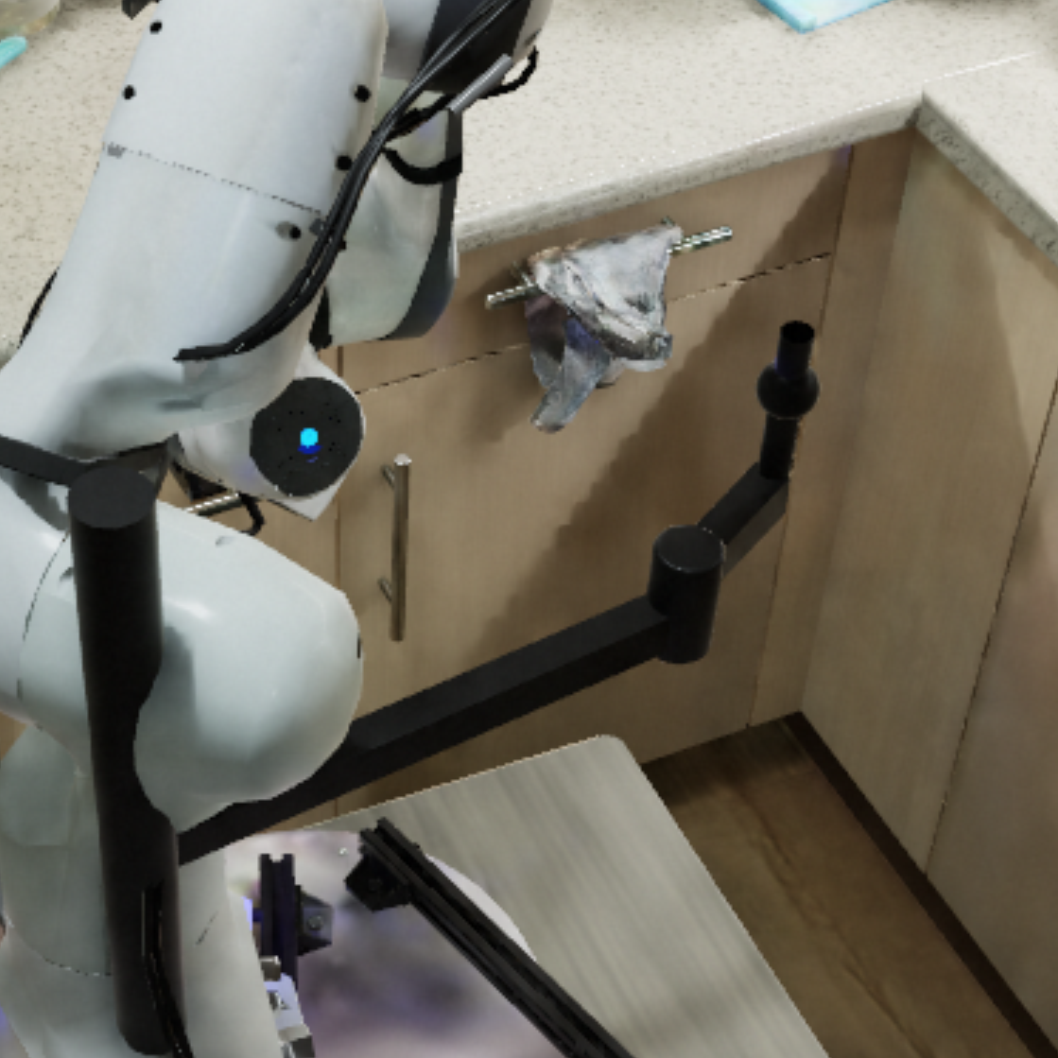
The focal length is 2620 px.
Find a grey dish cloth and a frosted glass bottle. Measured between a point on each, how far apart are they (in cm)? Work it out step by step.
Grey dish cloth: pixel (614, 304), depth ≈ 193.8 cm
Frosted glass bottle: pixel (15, 7), depth ≈ 201.6 cm
Difference across the image ≈ 50.6 cm
Depth difference = 201.6 - 193.8 = 7.8 cm
Distance = sqrt(difference across the image^2 + depth difference^2) = sqrt(50.6^2 + 7.8^2) = 51.2 cm
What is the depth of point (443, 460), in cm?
208.1
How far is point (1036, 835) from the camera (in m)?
2.165
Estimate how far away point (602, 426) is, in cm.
212.5
